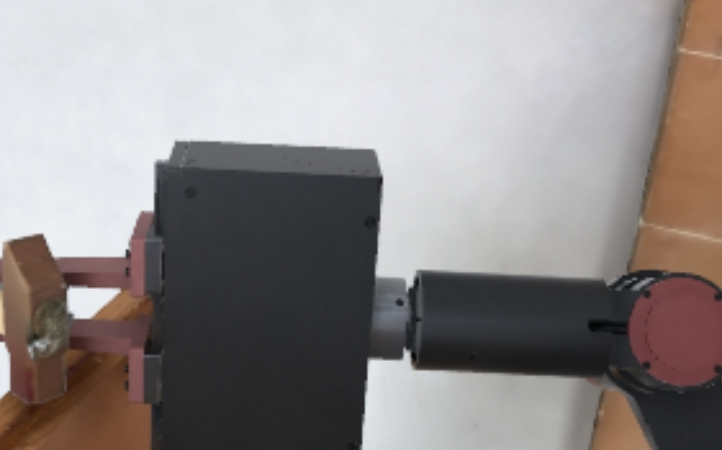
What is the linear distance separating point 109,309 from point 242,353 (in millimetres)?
119

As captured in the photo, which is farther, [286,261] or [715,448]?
[715,448]

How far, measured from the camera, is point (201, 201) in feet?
1.55

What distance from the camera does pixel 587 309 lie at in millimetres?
505

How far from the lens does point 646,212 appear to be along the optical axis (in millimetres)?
1039

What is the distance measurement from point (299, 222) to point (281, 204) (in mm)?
11

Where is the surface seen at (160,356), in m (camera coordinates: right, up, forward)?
(-0.086, -0.056, 0.503)

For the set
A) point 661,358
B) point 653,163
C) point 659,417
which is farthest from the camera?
point 653,163

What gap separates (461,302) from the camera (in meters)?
0.50

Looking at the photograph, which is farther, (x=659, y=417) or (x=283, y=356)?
(x=659, y=417)

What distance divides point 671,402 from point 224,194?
0.23 m

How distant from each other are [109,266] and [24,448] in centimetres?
8.3

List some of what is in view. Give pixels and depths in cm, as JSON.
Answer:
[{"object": "hammer", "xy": [39, 307], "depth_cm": 46.9}]

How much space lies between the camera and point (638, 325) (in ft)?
1.70

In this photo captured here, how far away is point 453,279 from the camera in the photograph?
50.9cm

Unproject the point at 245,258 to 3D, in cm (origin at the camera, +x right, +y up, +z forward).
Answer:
(-4.7, -1.4, 48.2)

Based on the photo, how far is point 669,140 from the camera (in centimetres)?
102.9

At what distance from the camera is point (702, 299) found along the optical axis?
1.706 ft
